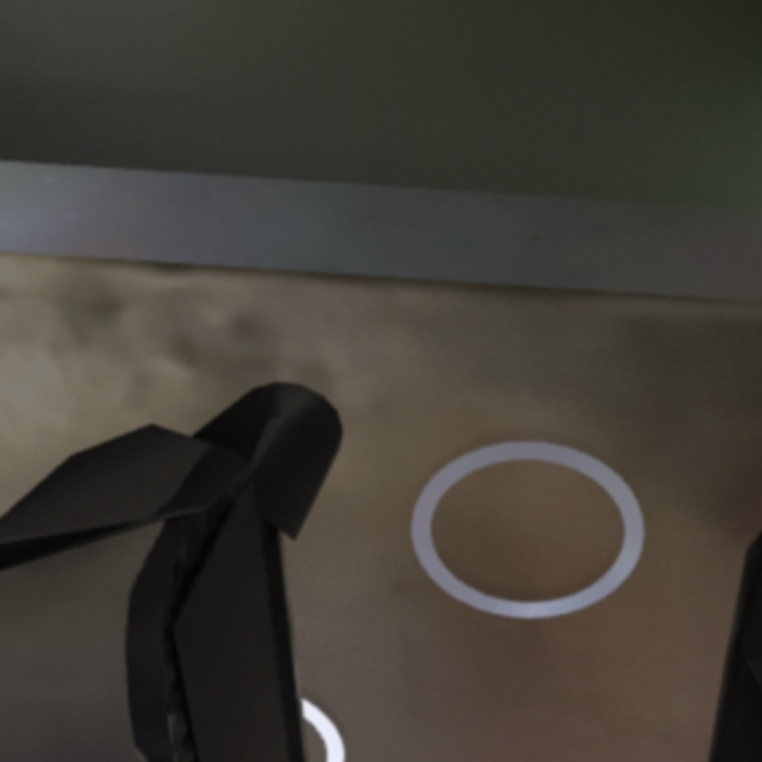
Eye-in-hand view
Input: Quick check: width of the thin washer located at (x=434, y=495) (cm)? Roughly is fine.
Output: That'd be about 3 centimetres.
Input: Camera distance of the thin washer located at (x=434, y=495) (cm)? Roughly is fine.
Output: Depth: 14 centimetres.
